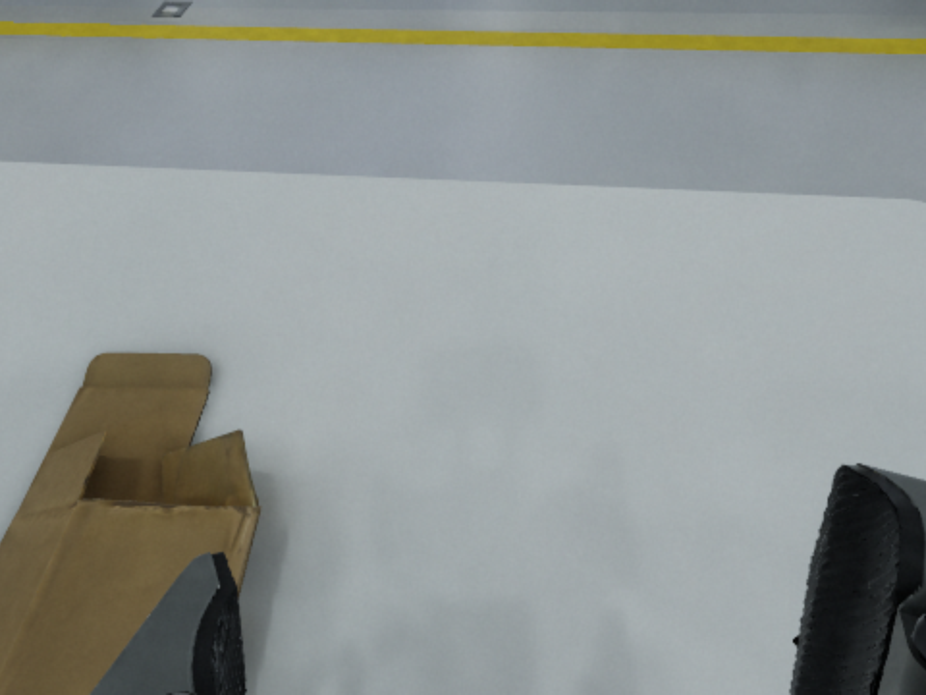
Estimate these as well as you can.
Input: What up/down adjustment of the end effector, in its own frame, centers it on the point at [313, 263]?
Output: 43 mm up
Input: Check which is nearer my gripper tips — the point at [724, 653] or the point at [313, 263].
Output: The point at [724, 653]
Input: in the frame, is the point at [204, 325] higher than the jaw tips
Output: Yes
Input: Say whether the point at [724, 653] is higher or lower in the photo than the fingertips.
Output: Lower
